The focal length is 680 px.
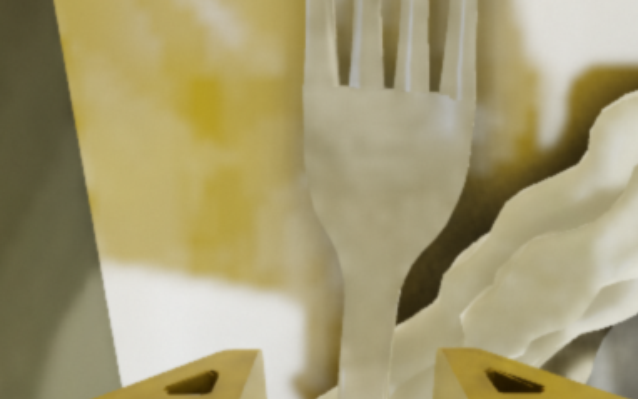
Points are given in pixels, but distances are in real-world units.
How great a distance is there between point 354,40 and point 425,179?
0.071ft

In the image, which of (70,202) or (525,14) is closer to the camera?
(525,14)

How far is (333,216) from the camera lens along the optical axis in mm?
100

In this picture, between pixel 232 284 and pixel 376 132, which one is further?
pixel 232 284

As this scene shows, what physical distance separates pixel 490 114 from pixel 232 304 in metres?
0.059

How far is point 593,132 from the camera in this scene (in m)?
0.085

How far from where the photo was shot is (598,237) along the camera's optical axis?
0.284ft

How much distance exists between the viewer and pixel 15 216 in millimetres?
103

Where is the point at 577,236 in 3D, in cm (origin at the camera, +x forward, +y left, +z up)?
(8.8, -3.3, -0.5)

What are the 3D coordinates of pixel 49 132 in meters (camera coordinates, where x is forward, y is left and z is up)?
(0.108, 0.043, 0.011)

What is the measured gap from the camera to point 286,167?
0.108 metres

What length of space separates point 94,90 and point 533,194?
70mm

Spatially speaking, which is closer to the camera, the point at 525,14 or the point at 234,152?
the point at 525,14

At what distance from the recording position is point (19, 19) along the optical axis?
0.316 feet

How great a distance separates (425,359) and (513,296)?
2.0 cm

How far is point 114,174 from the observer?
0.384 feet

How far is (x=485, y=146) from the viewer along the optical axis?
0.098m
